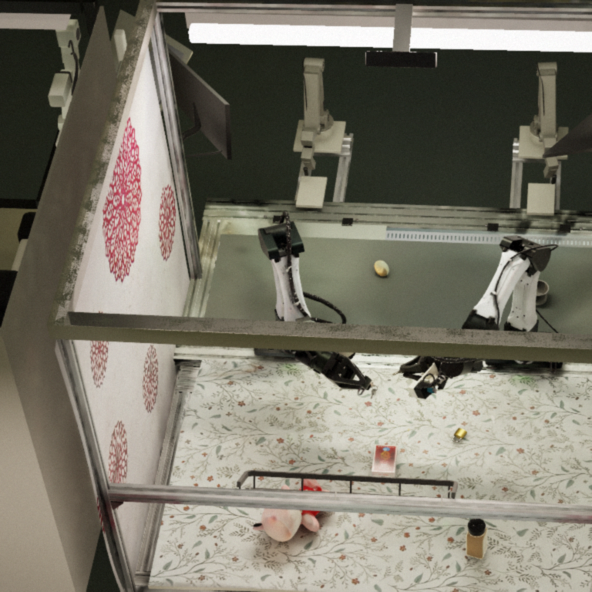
The red card box located at (387, 460) and the point at (162, 21): distance? A rough figure will do. Write numbers in words.
One hundred twenty-one centimetres.
The point at (301, 401) or the point at (408, 334): which one is farther away from the camera?
The point at (301, 401).
How far does the camera sit from the red card box located at (387, 460)? A rough figure will do. Write numbers in words.
Four hundred fifty-four centimetres.
Need depth of the brown jar located at (476, 549) from the camera. A rough figure will do. Write numbers in words.
Four hundred thirty-two centimetres.
Estimate depth: the point at (224, 549). A rough figure will do. Write numbers in words.
Four hundred forty-two centimetres.
More than 200 centimetres between the camera and the point at (385, 440)? Answer yes or no.
Yes.
